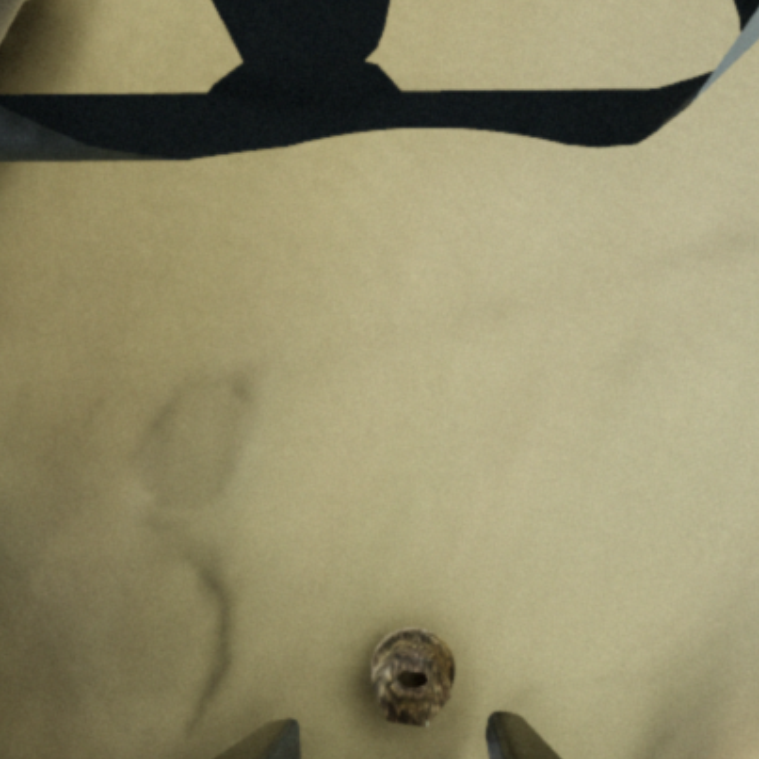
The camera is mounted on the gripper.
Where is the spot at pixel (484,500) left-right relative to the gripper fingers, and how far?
Right: 16 mm.

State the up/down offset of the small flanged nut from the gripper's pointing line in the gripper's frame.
Up: 11 mm.

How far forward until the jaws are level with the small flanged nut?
Approx. 12 mm.

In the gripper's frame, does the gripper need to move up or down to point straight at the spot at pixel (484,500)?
Up.

